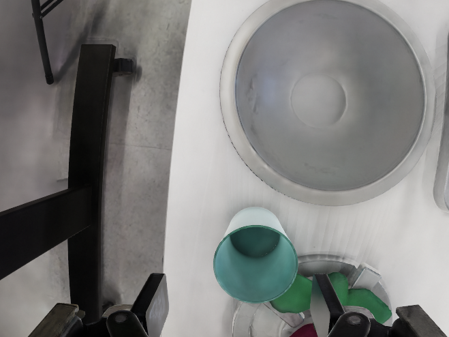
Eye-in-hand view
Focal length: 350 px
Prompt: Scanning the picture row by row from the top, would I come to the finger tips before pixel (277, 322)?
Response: Yes.

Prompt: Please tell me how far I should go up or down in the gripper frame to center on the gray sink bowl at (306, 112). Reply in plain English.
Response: The gray sink bowl is 3.2 in up.

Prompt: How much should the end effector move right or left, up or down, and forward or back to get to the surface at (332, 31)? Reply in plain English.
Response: 3.0 in to the right, 6.0 in up and 5.3 in forward.

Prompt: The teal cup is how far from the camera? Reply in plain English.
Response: It's roughly 10.0 in from the lens.

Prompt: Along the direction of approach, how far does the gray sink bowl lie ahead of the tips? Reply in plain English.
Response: 6.1 in ahead.

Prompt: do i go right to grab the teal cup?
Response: yes

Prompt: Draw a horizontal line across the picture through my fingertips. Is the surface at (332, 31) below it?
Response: No.

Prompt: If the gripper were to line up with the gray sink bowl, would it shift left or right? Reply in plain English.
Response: It's right for the gray sink bowl.

